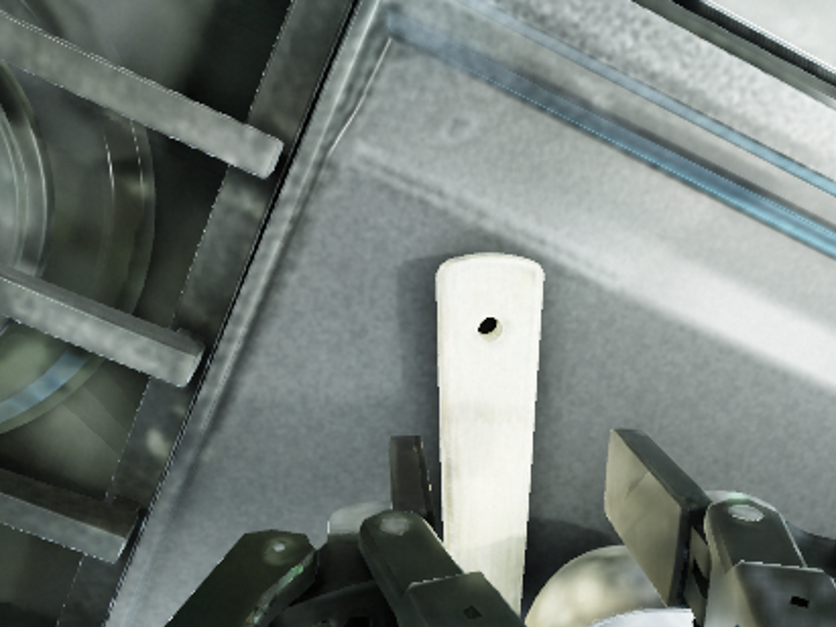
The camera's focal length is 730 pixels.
Operator: In this wrist-cam shot, is the black stovetop at column 236, row 206 on the left or the right side of the fingers?
Robot: left
Operator: How far into the scene is the black stovetop at column 236, row 206, counting from the camera, in cm? Number only.
Robot: 20.2
Operator: What's the planar correction from the current tool axis to the surface at column 800, row 29, in cm?
Robot: 8.2 right, then 10.0 up
Operator: How far up or down in the gripper frame must the TCP shift to be aligned with the black stovetop at column 236, row 206, in cm?
Robot: 5.5 up
Operator: I'm the arm. In my wrist camera, how far is the surface at column 375, row 229 above or below where I'm pointing, in cm?
Robot: 5.0 up
Operator: How much more must the gripper move forward for its fingers to be level with the surface at column 800, row 29, in cm? Number only.
Robot: 5.4
